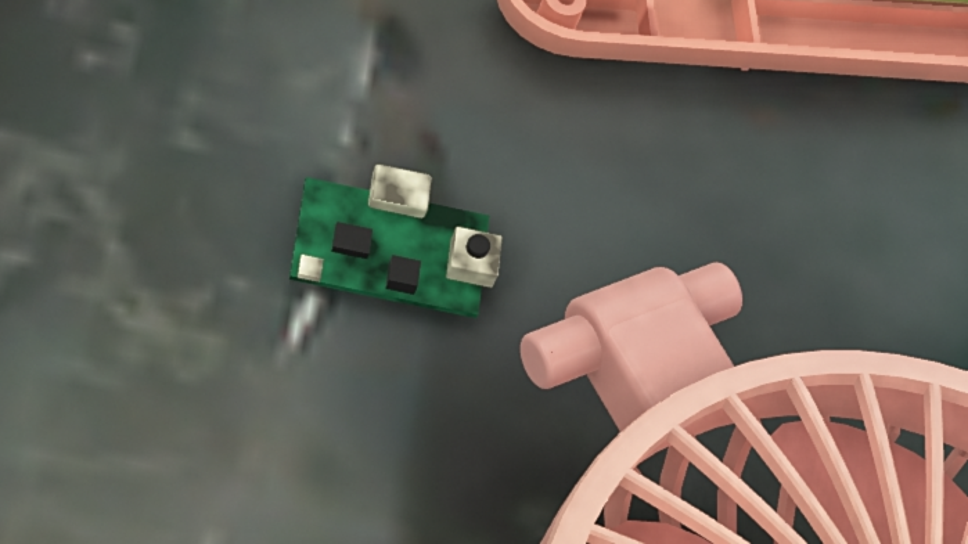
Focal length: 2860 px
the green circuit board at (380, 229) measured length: 2.8 cm
